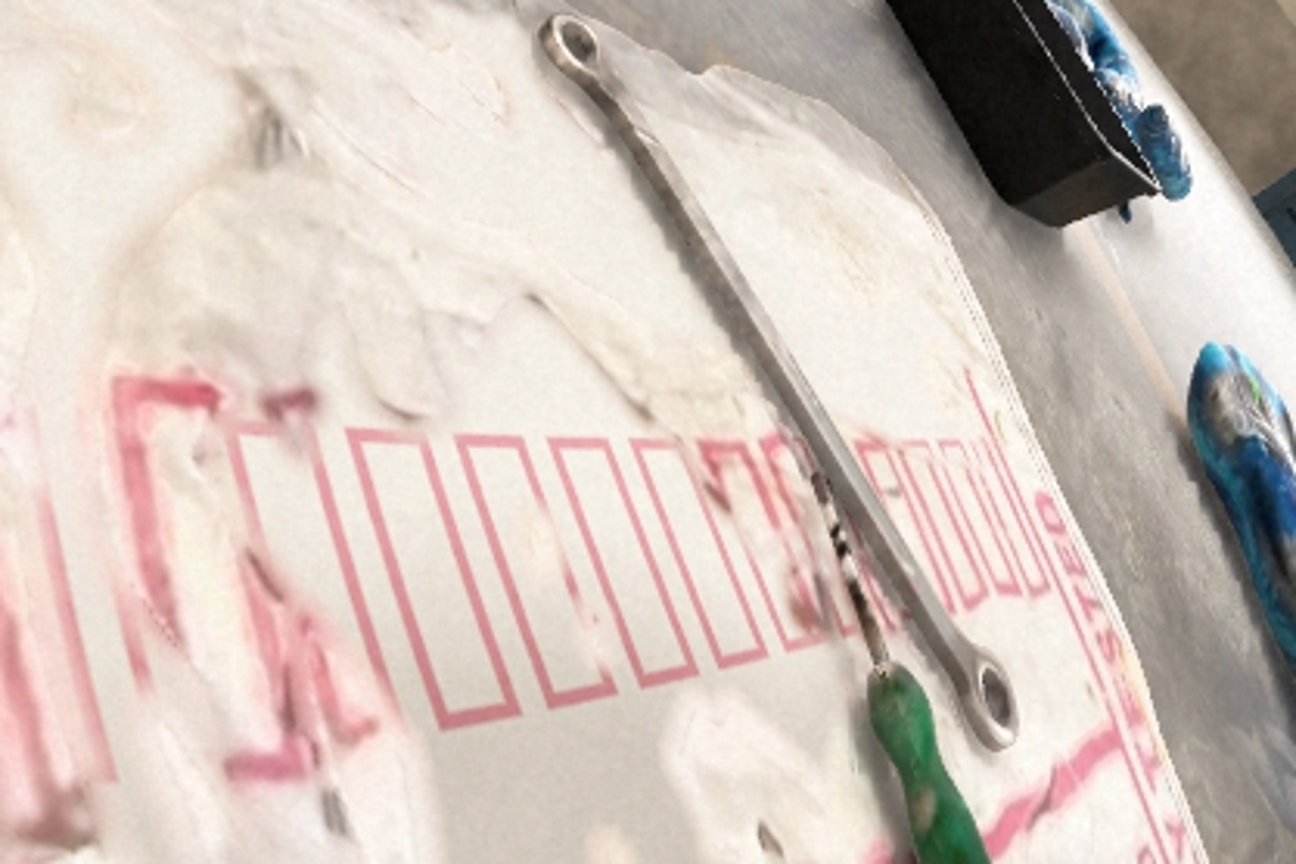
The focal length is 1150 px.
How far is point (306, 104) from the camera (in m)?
0.215
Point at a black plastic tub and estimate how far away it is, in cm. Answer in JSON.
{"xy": [1064, 132], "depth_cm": 53.0}
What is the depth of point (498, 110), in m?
0.265
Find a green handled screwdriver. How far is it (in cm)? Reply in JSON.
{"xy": [937, 809], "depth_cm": 23.0}
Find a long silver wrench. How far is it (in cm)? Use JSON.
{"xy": [893, 557], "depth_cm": 28.5}
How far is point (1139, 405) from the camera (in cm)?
57.0
